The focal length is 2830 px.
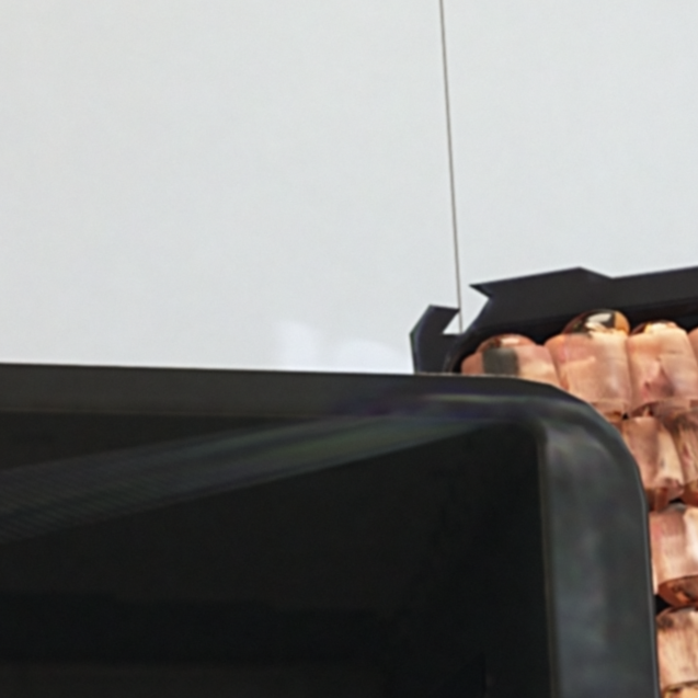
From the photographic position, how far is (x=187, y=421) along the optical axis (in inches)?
41.47

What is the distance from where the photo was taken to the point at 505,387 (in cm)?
106.8

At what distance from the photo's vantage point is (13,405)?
1033 millimetres

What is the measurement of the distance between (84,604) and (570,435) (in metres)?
0.26

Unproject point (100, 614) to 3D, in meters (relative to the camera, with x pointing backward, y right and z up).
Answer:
(-1.221, -0.107, -0.114)

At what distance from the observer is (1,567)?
3.832 ft

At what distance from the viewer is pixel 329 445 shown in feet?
3.54

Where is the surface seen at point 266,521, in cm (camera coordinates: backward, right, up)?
(-114.1, -3.3, -6.9)

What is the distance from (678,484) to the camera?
4.306ft

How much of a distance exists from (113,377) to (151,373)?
0.047ft

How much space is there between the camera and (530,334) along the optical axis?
1347mm

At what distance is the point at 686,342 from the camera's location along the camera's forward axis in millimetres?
1339

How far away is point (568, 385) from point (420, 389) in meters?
0.27

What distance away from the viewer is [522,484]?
3.575ft

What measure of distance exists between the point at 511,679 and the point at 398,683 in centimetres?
19.2

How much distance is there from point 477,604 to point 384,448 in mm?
99

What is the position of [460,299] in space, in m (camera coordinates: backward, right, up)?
(-2.323, 0.092, 0.041)
